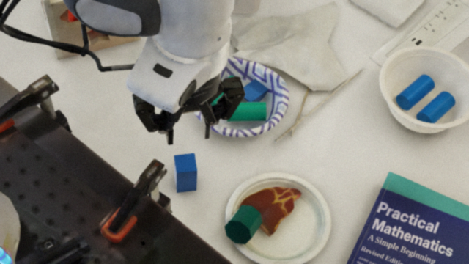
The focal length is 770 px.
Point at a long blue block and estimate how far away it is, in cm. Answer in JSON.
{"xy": [438, 105], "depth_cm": 117.5}
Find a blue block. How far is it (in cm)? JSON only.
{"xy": [181, 169], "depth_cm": 106.6}
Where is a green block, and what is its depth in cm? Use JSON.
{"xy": [250, 215], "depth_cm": 104.8}
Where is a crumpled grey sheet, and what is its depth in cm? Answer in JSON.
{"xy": [284, 41], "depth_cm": 125.7}
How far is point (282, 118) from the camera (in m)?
1.191
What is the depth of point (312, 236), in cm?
108.0
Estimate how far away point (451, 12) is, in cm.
132.6
